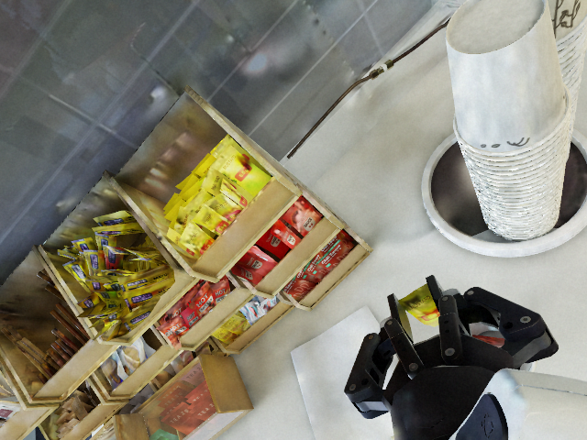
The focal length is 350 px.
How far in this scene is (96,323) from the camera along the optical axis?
0.453 meters

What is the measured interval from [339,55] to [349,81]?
0.059 metres

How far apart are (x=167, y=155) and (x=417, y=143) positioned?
1.495ft

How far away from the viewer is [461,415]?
0.172 m

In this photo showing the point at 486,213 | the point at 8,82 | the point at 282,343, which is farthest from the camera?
the point at 282,343

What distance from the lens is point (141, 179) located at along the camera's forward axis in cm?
47.6

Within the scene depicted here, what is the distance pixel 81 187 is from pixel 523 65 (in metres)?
0.559

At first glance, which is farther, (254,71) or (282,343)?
(282,343)

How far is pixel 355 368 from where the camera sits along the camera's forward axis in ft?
0.896

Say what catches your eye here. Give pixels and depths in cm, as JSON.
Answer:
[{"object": "yellow condiment packets", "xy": [139, 282], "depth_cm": 42.9}, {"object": "wooden tea box", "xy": [222, 376], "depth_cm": 64.8}]

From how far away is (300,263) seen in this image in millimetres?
549

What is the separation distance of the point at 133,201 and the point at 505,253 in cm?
51.5

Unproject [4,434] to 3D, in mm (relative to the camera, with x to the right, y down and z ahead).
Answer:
(-457, 340, 533)

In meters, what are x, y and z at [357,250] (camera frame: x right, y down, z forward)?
(0.109, 0.053, 0.620)

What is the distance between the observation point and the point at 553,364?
47.0 cm

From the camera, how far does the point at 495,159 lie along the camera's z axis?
0.333 meters

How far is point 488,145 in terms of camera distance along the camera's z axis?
32.3 cm

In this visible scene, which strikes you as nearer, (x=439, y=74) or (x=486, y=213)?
(x=486, y=213)
